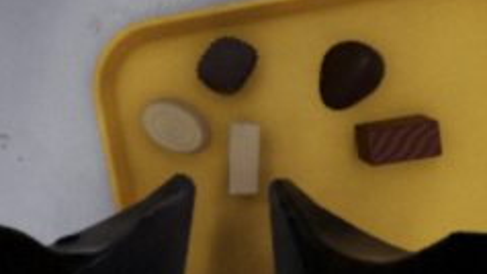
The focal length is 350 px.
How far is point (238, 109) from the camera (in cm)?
18.7
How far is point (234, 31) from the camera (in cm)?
18.2
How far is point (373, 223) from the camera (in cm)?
19.1
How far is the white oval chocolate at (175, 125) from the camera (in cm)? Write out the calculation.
True size ≈ 3.7 cm
Edge pixels: (150, 100), (202, 152)
Apparent size = sqrt((202 - 150)^2 + (152 - 100)^2) = 74 px
Distance from the camera = focal length * true size / apparent size = 350 * 3.7 / 74 = 17.5 cm
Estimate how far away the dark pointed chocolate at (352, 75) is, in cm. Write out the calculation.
True size ≈ 3.2 cm
Edge pixels: (352, 41), (352, 106)
Apparent size = 106 - 41 = 65 px
Distance from the camera = focal length * true size / apparent size = 350 * 3.2 / 65 = 17.2 cm
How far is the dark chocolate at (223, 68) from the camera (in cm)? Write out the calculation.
True size ≈ 2.9 cm
Edge pixels: (212, 91), (239, 39)
Apparent size = sqrt((239 - 212)^2 + (91 - 39)^2) = 59 px
Distance from the camera = focal length * true size / apparent size = 350 * 2.9 / 59 = 17.2 cm
